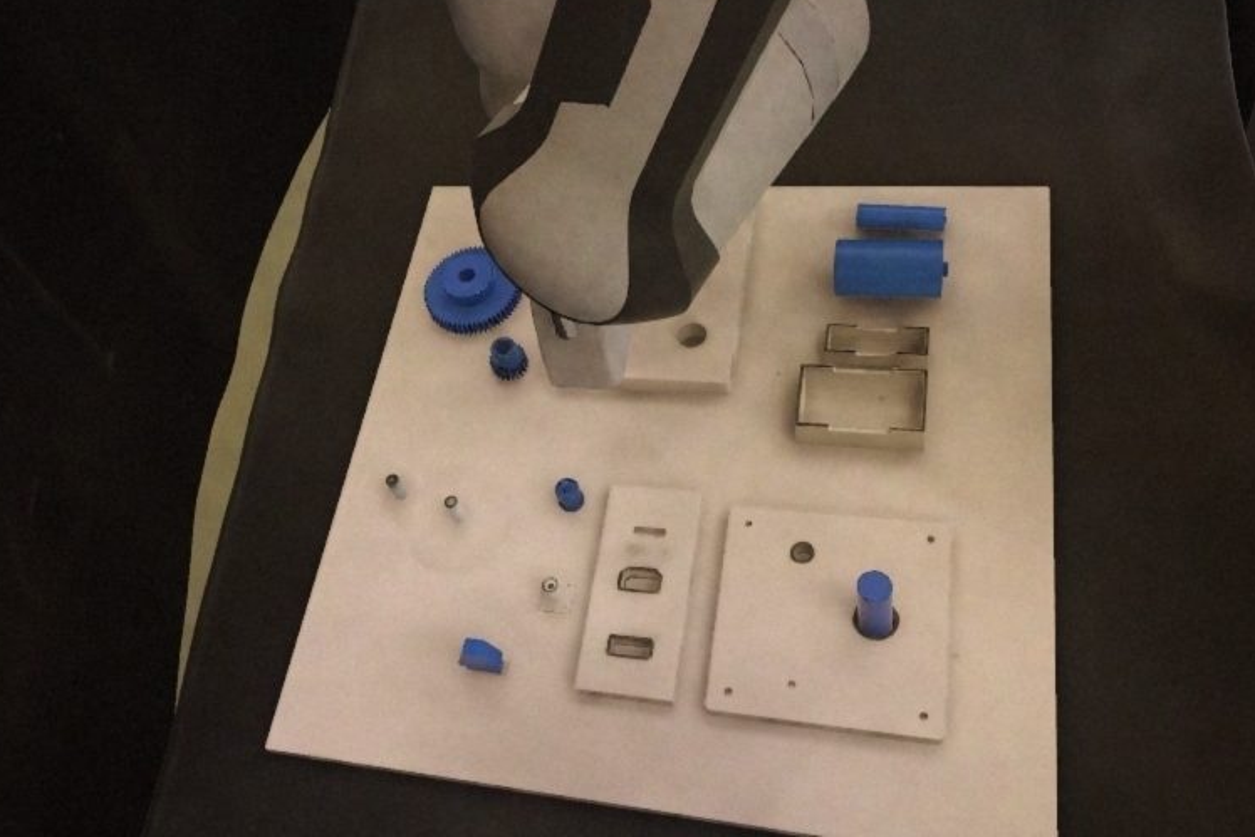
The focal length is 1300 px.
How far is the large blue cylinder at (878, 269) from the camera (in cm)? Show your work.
Actual size ≈ 6.1 cm
Opposite edges: (834, 269), (947, 269)
Apparent size = 947 - 834 = 113 px
Distance from the camera = focal length * actual size / apparent size = 1300 * 6.1 / 113 = 70.2 cm
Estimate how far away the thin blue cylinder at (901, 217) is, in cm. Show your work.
Actual size ≈ 5.0 cm
Opposite edges: (856, 215), (946, 219)
Apparent size = sqrt((946 - 856)^2 + (219 - 215)^2) = 90 px
Distance from the camera = focal length * actual size / apparent size = 1300 * 5.0 / 90 = 72.2 cm
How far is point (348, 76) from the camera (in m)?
0.974
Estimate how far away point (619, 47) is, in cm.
37.4
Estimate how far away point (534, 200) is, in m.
0.446
